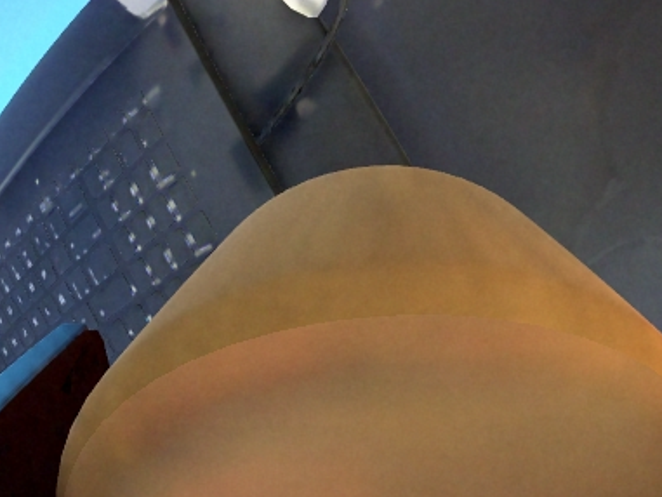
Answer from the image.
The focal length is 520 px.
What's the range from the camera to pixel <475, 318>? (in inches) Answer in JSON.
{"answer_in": 1.5}
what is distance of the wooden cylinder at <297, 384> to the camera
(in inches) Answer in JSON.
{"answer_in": 1.5}
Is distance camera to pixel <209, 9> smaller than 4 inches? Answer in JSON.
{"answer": false}
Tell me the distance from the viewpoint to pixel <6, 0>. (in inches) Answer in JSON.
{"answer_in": 7.6}
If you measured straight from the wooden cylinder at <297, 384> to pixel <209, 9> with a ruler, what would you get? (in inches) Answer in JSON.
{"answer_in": 9.5}
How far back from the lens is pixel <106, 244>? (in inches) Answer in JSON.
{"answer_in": 10.4}
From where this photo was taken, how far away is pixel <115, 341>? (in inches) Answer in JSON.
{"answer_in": 10.9}
